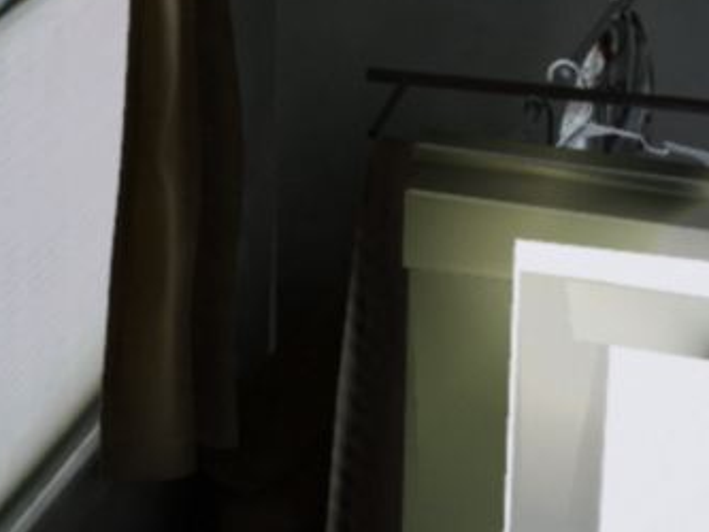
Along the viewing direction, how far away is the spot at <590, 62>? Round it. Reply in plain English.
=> 4.2 m from the camera.
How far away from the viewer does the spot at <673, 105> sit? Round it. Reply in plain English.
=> About 2.1 m from the camera.
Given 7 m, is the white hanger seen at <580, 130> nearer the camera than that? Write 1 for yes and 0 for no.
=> 1
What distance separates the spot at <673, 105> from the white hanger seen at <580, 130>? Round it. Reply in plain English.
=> Close to 1.9 m.
